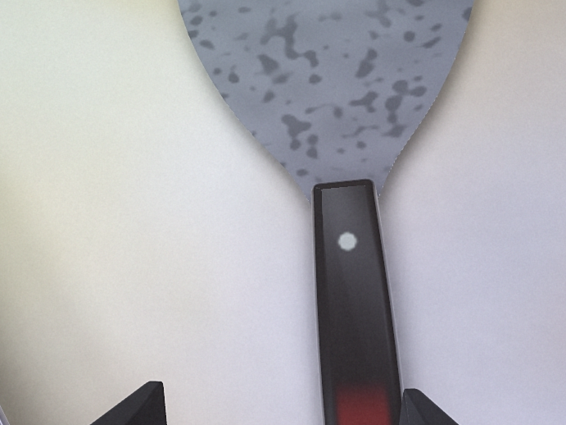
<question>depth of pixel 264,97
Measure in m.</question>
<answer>About 0.198 meters.</answer>
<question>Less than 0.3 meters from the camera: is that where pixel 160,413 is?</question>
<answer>Yes.</answer>
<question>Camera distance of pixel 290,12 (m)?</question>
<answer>About 0.205 meters.</answer>
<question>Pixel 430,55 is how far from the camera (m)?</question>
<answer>About 0.192 meters.</answer>
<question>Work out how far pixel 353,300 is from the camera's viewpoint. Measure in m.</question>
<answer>About 0.168 meters.</answer>
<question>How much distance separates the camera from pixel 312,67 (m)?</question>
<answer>About 0.198 meters.</answer>
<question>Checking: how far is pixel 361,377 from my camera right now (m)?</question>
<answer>About 0.162 meters.</answer>
